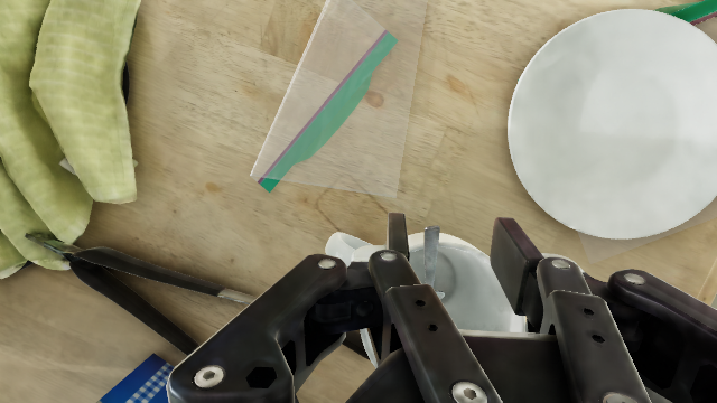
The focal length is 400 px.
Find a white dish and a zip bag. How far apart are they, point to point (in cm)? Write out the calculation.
White dish: pixel (575, 141), depth ≈ 32.1 cm
Zip bag: pixel (313, 130), depth ≈ 33.7 cm
Offset across the image ≈ 21.0 cm
Depth offset = 33.7 - 32.1 = 1.6 cm
Total distance = √(offset across the image² + depth offset²) = √(21.0² + 1.6²) = 21.1 cm
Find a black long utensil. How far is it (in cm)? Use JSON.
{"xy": [84, 268], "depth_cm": 34.0}
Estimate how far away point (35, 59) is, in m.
0.305
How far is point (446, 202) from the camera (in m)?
0.337
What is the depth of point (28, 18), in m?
0.311
